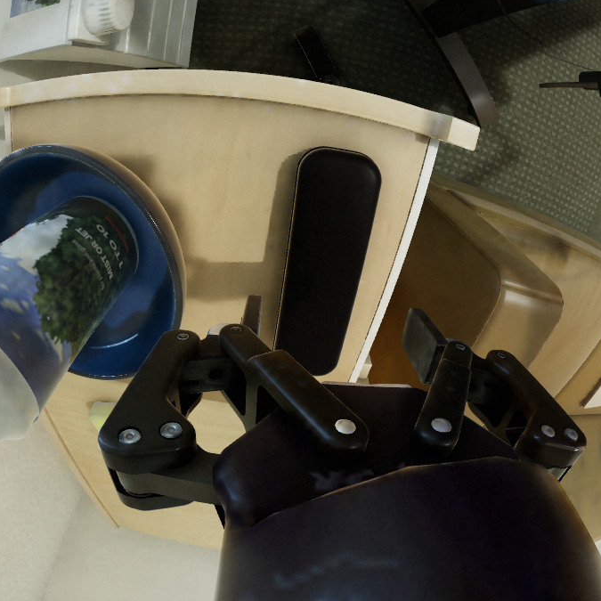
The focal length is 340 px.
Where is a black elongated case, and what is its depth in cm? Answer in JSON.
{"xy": [325, 179], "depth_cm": 19.6}
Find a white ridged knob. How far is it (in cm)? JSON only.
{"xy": [114, 6], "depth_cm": 22.0}
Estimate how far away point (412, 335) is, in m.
0.151
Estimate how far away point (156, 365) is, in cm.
9.6
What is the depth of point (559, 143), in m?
0.698
